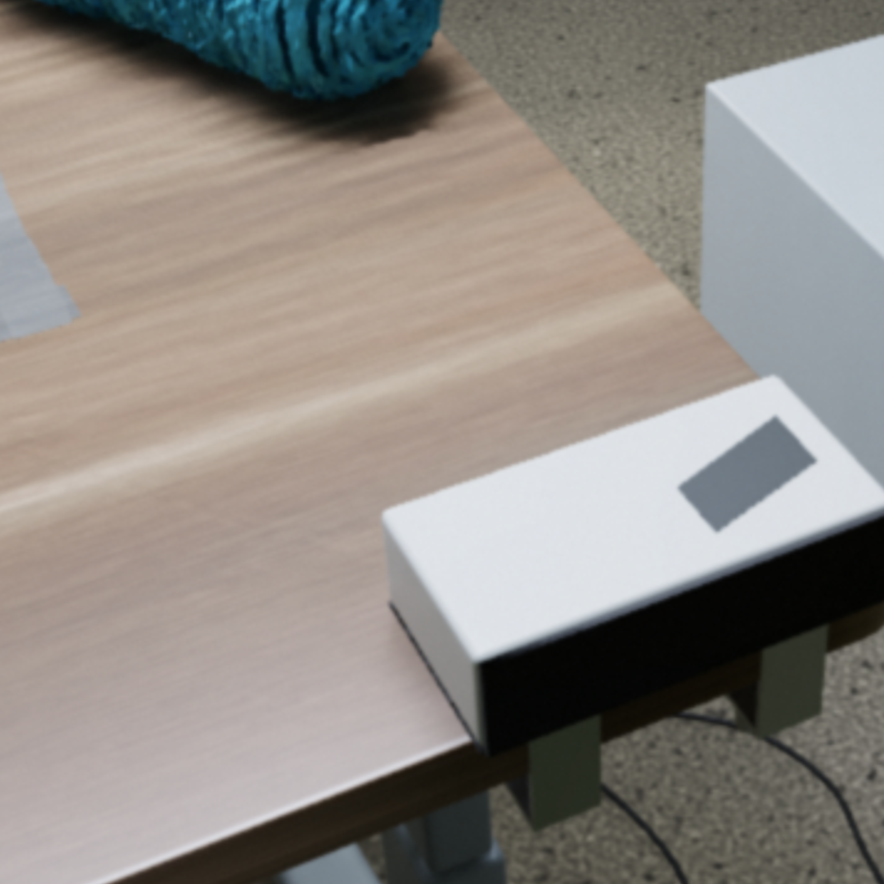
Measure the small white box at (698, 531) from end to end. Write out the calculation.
Physical size: about 14.9 cm
Edges: (412, 644), (863, 467)
Apparent size = sqrt((863 - 412)^2 + (644 - 467)^2) = 484 px
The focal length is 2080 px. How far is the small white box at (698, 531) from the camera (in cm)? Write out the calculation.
Depth = focal length * physical size / apparent size = 2080 * 14.9 / 484 = 64.0 cm
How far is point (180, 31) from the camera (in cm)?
89.8
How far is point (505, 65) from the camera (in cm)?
257.8
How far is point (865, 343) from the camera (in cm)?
181.4
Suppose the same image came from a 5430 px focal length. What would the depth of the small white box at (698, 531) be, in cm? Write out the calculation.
Depth = focal length * physical size / apparent size = 5430 * 14.9 / 484 = 167.2 cm
